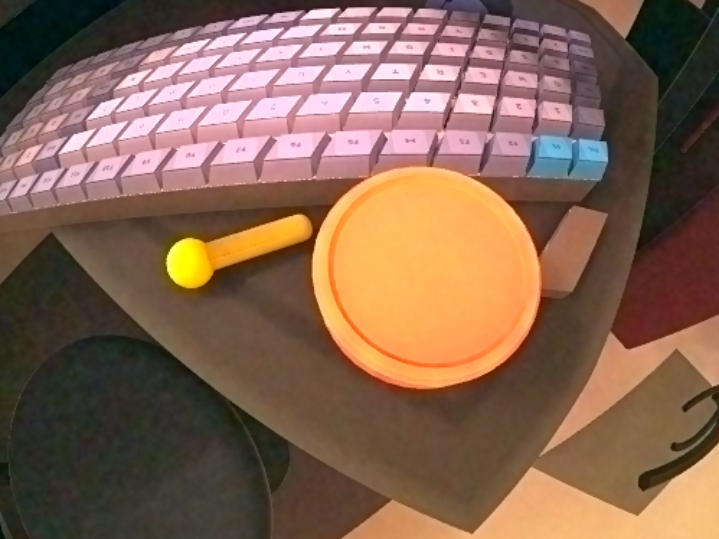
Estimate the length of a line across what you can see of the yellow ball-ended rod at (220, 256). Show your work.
Physical span ≈ 4.9 cm
Edges: (167, 268), (309, 237)
Span in the image = √((309 − 167)² + (268 − 237)²) = 145 px
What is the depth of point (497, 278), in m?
0.064
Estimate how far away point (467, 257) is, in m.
0.066
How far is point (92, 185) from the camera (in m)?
0.115
